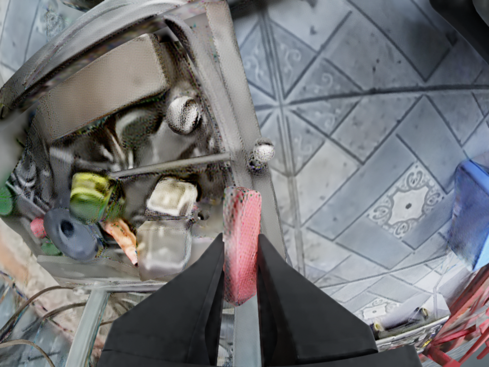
does the gripper need to shift left to line up with the brown block
Write 1 for yes and 0 for no.
Answer: 1
I want to touch the rod. How should I move, in my own frame?
Answer: 42 mm left, 13 mm up and 63 mm forward to get there.
What's the depth to the brown block?
Answer: Roughly 144 mm from the viewpoint.
The green yellow cylinder right of the gripper? Write 1 for yes and 0 for no.
Answer: 0
In a straight line, how far is the translucent plastic box near (x=172, y=246) from the fingertips?
Answer: I estimate 115 mm.
Going by the picture from the wrist, should the gripper shift up or shift down to point at the brown block?
Answer: Move the hand up.
Measure the gap from the fingertips to the dark grey disc.
Answer: I'd put it at 215 mm.
What's the camera depth reading for the green yellow cylinder?
Answer: The green yellow cylinder sits about 185 mm away.
